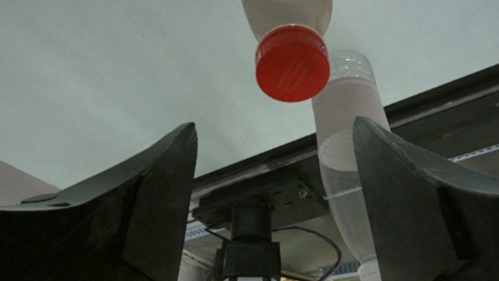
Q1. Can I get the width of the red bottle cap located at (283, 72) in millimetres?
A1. 38

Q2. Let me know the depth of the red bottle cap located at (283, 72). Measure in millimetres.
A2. 172

